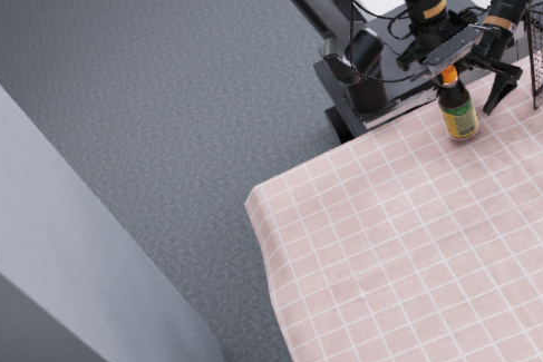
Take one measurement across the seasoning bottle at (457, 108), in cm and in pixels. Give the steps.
Real size ≈ 5.3 cm
Edge pixels: (441, 113), (472, 104)
Size in the image = √((472 − 441)² + (113 − 104)²) = 32 px
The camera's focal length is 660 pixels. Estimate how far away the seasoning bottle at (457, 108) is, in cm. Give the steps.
Distance = focal length × real size ÷ size in the image = 660 × 5.3 ÷ 32 = 109.3 cm
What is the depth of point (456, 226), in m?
1.10
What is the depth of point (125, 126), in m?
2.82
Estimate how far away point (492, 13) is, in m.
1.18
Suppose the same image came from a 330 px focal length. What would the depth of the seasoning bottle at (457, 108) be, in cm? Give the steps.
Distance = focal length × real size ÷ size in the image = 330 × 5.3 ÷ 32 = 54.7 cm
